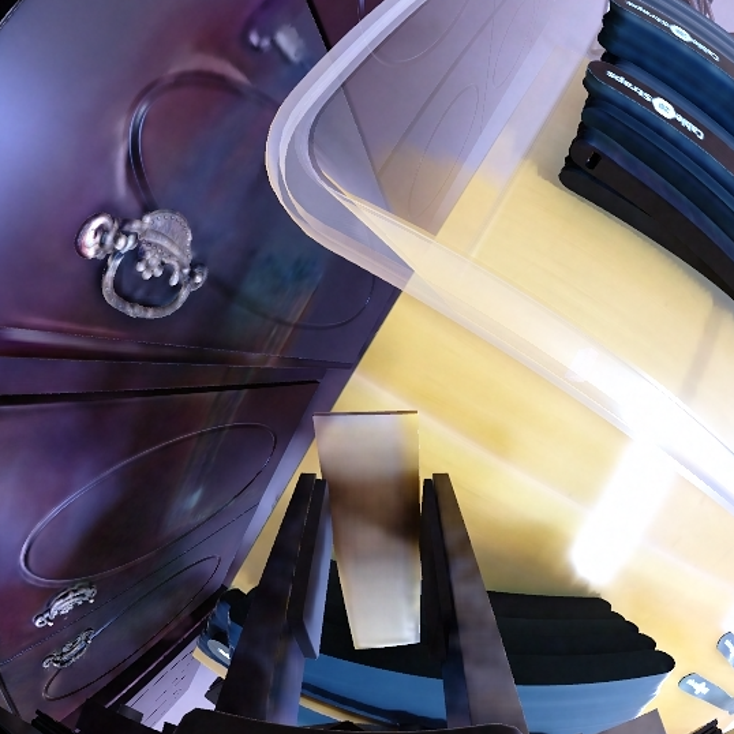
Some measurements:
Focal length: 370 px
| the dark red cabinet at (x=33, y=557) forward distance from tips along the tool axis | 1.9 centimeters |
| shift to point the jaws at the dark red cabinet at (x=33, y=557) | 27.4 centimeters left and 13.2 centimeters down |
